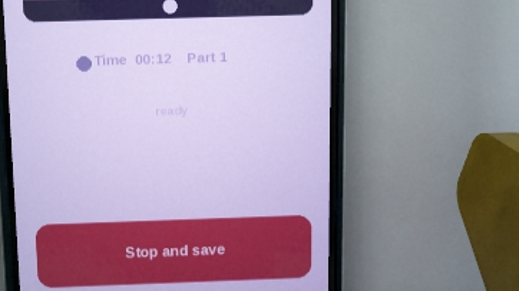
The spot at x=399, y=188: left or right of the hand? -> right
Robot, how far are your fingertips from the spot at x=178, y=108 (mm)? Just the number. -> 39
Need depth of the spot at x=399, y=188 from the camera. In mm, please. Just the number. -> 150
